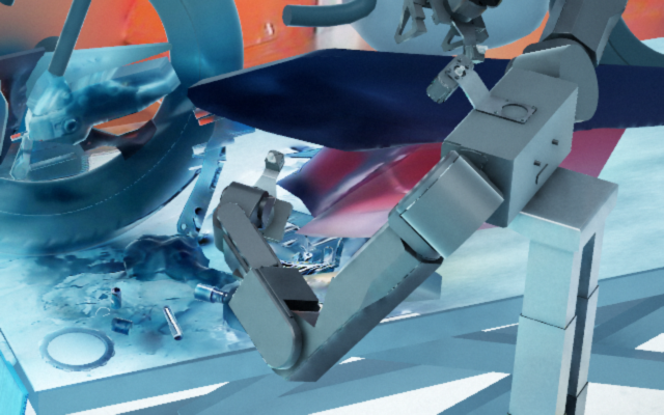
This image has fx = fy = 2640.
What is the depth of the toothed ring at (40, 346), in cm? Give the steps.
Actual size ≈ 11.9 cm
Opposite edges: (38, 349), (113, 349)
Size in the image = 113 − 38 = 75 px
Depth = focal length × actual size ÷ size in the image = 2640 × 11.9 ÷ 75 = 418.9 cm
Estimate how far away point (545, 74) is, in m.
4.040
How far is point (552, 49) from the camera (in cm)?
407.4
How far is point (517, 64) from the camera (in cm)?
408.3
